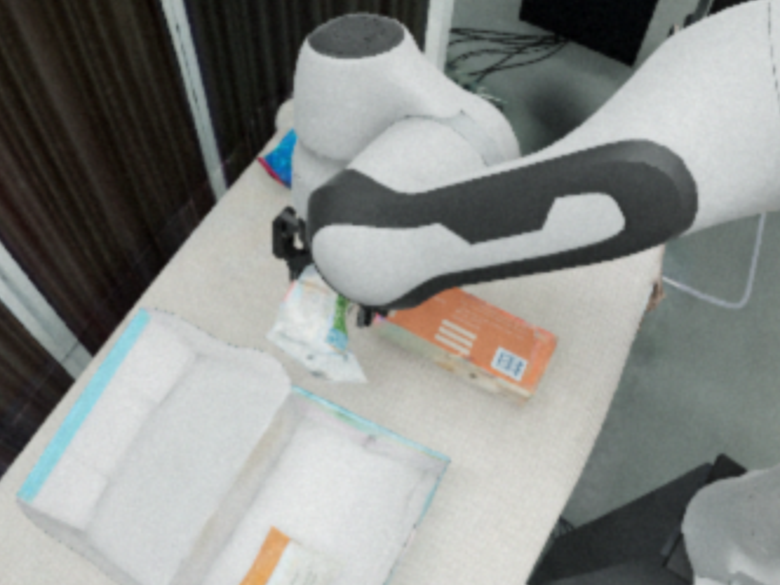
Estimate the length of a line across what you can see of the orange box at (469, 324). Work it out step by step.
Actual size ~ 9.8 cm
Endpoints: (447, 370), (482, 300)
Apparent size = sqrt((482 - 447)**2 + (370 - 300)**2) = 78 px
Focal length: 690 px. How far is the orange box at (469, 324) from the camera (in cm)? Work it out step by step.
Depth = focal length * actual size / apparent size = 690 * 9.8 / 78 = 86.7 cm
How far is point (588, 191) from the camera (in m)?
0.309
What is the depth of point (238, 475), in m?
0.719
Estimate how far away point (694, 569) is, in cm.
67.7
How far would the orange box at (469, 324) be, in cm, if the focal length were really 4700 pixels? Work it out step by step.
Depth = focal length * actual size / apparent size = 4700 * 9.8 / 78 = 590.5 cm
